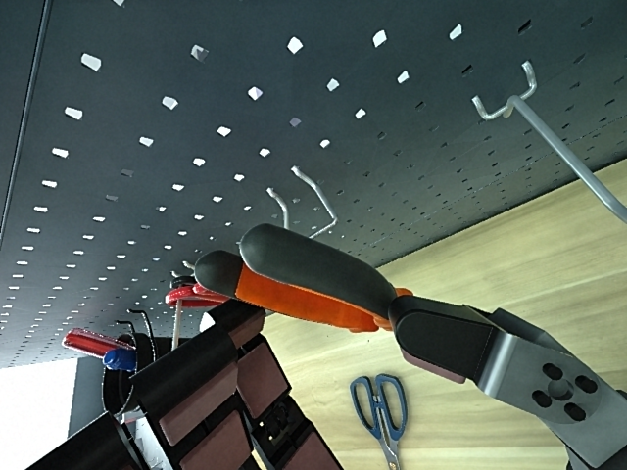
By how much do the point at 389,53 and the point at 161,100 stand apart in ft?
0.32

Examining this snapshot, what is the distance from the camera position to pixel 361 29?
0.10m

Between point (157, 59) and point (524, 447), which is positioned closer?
point (157, 59)

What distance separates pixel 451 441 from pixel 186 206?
0.41 m

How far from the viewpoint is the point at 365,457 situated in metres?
0.38

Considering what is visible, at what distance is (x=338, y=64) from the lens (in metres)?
0.11

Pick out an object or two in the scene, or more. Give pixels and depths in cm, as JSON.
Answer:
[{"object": "blue-handled scissors", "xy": [392, 433], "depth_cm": 35.7}]

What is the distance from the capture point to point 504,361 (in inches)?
2.91

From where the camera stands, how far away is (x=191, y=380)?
7.2cm

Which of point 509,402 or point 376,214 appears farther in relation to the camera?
point 376,214

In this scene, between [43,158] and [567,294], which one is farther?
[567,294]

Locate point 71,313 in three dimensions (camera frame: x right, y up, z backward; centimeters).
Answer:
(-26.7, -8.7, -28.2)

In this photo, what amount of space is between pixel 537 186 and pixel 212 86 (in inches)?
13.84

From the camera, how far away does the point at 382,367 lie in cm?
39.0

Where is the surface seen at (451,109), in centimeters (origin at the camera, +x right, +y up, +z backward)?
(8.0, 7.3, -14.9)

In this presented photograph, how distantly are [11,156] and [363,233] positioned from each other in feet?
0.85

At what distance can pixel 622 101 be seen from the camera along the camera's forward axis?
0.18m

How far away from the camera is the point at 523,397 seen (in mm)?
73
